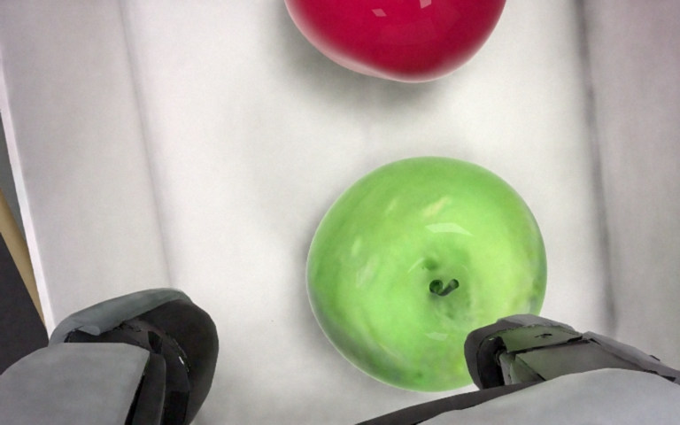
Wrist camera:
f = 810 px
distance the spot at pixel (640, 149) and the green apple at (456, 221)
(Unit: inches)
3.1 inches
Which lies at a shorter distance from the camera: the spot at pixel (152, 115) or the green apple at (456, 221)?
The green apple at (456, 221)
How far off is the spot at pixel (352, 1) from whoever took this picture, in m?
0.243 metres
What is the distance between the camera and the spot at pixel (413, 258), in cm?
25.6 centimetres
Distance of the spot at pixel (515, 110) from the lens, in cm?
31.7 centimetres
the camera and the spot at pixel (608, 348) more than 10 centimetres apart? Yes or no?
Yes
